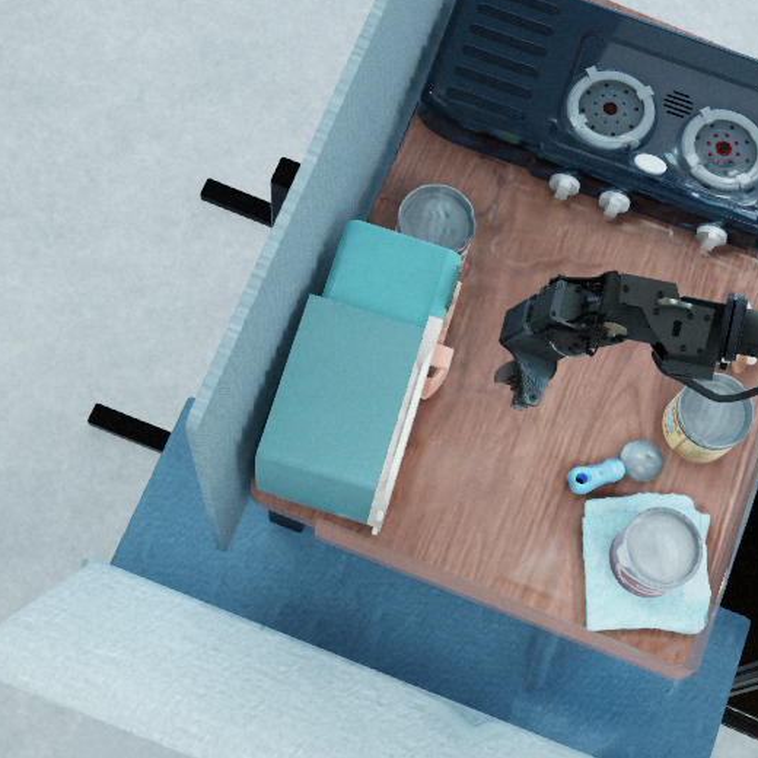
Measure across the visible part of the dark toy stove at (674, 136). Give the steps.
Real size ≈ 17.9 cm
Endpoints: (647, 215), (708, 42)
Size in pixels = sqrt((708 - 647)^2 + (215 - 42)^2) = 183 px
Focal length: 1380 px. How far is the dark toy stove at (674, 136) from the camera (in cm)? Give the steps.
Depth = focal length * real size / size in pixels = 1380 * 17.9 / 183 = 135.0 cm
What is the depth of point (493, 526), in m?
1.175
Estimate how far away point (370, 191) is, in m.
1.309
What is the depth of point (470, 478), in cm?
118.5
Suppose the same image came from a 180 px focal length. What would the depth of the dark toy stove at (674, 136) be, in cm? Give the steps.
Depth = focal length * real size / size in pixels = 180 * 17.9 / 183 = 17.6 cm
